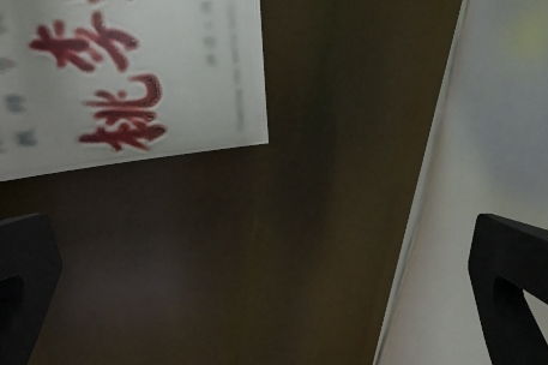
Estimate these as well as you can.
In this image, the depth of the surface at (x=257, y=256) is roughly 199 millimetres.
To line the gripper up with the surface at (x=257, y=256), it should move 10 millimetres left and 55 millimetres down.
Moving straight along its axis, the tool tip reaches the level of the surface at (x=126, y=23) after 63 millimetres.
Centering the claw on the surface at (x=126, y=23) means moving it 44 millimetres left and 34 millimetres up.
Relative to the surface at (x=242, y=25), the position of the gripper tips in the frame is lower.
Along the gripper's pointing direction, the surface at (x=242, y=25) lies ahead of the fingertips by 74 millimetres.
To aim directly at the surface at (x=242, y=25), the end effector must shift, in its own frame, up.
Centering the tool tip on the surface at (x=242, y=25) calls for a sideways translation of 11 millimetres left.
